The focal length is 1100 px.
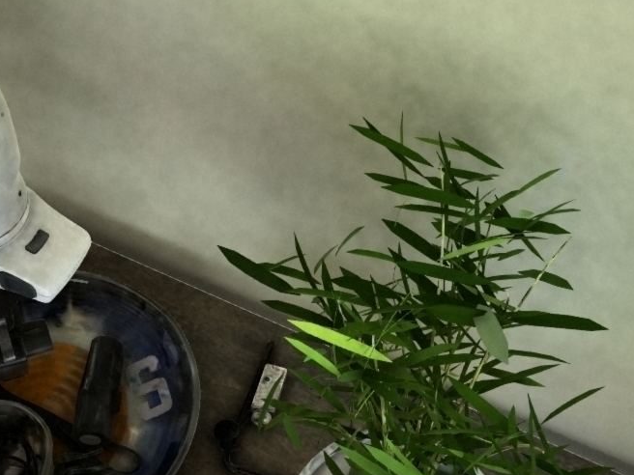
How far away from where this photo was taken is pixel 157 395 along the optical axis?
1026 millimetres

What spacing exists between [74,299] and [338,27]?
44.0 centimetres

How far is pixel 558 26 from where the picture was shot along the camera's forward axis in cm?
69.0

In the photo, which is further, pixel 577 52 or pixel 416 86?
pixel 416 86

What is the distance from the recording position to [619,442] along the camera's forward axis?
1.02m

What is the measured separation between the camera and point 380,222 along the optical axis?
0.93m

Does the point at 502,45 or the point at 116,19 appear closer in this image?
the point at 502,45

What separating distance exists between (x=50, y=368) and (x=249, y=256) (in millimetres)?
214

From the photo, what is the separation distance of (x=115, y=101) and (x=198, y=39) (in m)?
0.14

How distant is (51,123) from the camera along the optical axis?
1.03 metres

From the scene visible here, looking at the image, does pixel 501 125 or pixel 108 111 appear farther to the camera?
pixel 108 111

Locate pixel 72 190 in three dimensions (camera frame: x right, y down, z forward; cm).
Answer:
(-24.4, -4.7, 110.4)

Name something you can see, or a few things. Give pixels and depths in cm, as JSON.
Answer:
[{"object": "potted plant", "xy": [345, 468], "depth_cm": 85.1}]

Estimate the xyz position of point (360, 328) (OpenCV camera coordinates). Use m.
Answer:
(0.024, 0.050, 0.606)

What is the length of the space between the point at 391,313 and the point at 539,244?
237 millimetres

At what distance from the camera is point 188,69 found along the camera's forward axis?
0.88 meters

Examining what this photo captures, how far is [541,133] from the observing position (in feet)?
2.52

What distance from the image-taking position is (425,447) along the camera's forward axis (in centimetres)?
59.8
